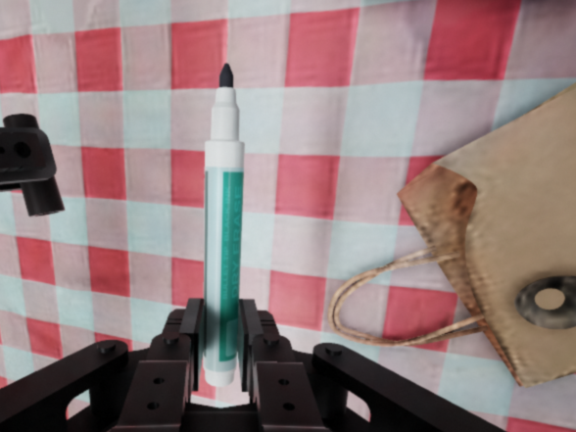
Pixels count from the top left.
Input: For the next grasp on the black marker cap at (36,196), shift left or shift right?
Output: left
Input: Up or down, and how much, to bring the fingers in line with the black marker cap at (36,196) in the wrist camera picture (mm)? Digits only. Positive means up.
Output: +51
